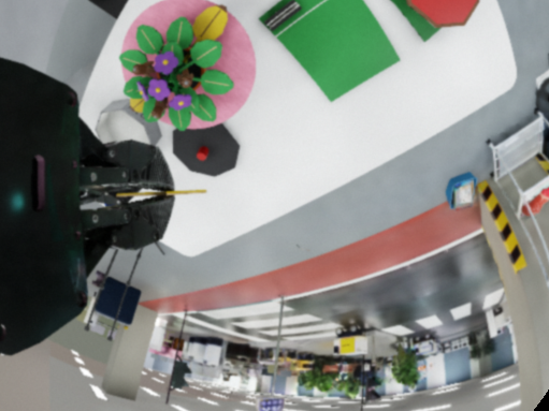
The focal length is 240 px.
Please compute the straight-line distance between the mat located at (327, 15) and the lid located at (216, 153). Around 14.0 inches.
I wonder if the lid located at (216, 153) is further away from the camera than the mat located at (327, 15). Yep.
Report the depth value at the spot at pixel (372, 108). Around 16.3 inches.
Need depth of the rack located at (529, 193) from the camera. Around 37.4 inches.
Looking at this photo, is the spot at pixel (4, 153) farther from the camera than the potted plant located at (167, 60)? Nope.
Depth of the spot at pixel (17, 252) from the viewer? Around 1.5 inches.
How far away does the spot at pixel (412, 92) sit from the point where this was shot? Around 14.8 inches.
